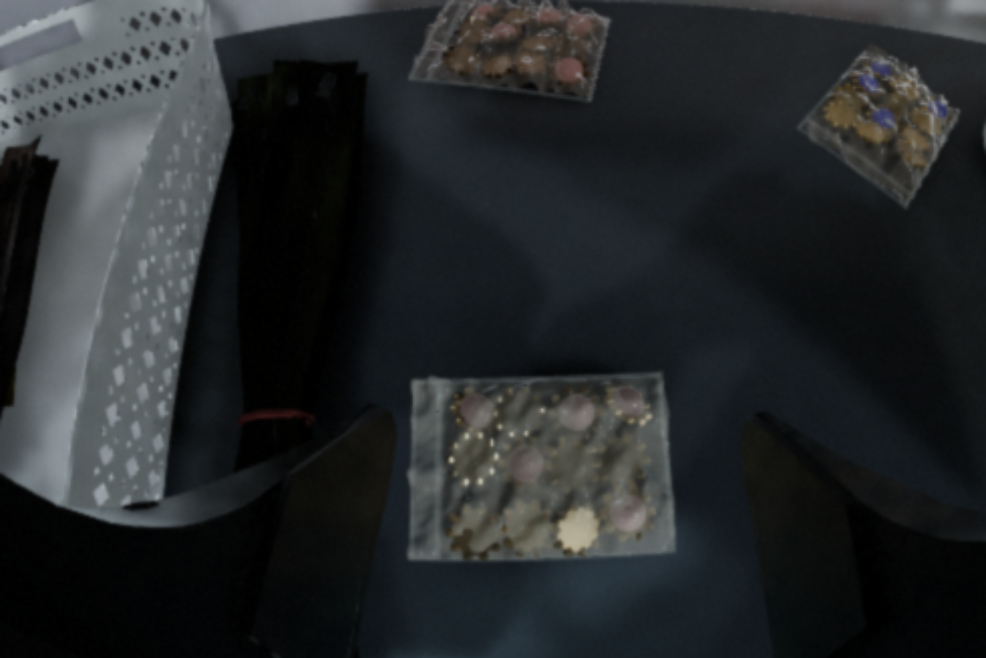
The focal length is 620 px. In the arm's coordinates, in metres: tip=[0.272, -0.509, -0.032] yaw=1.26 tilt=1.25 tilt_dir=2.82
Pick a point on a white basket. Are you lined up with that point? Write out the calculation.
White basket: pixel (63, 387)
Going straight down, the gripper lands at: (562, 448)
Offset right in the picture ≈ -0.204 m
Offset up in the picture ≈ 0.013 m
Picture right, in the arm's axes = (cos(yaw), sin(yaw)) = (cos(1.26), sin(1.26)) = (0.306, 0.952)
Picture up, in the arm's axes = (-sin(yaw), cos(yaw)) = (-0.952, 0.306)
Move = offset right · picture right + offset up · picture up = -0.204 · (0.306, 0.952) + 0.013 · (-0.952, 0.306) = (-0.075, -0.190) m
Target = tip + move = (0.272, -0.509) + (-0.075, -0.190) = (0.197, -0.699) m
Length of the move = √((-0.075)² + (-0.190)²) = 0.204 m
Lined up (within 0.02 m)? 0.204 ≥ 0.02, so no
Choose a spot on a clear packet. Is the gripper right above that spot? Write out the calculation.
Clear packet: pixel (612, 479)
Going straight down, the gripper lands at: (562, 448)
Offset right in the picture ≈ 0.014 m
Offset up in the picture ≈ -0.009 m
Picture right, in the arm's axes = (cos(yaw), sin(yaw)) = (cos(1.26), sin(1.26)) = (0.306, 0.952)
Picture up, in the arm's axes = (-sin(yaw), cos(yaw)) = (-0.952, 0.306)
Move = offset right · picture right + offset up · picture up = 0.014 · (0.306, 0.952) + (-0.009) · (-0.952, 0.306) = (0.013, 0.011) m
Target = tip + move = (0.272, -0.509) + (0.013, 0.011) = (0.285, -0.498) m
Length of the move = √(0.013² + 0.011²) = 0.017 m
Lined up (within 0.02 m)? 0.017 < 0.02, so yes
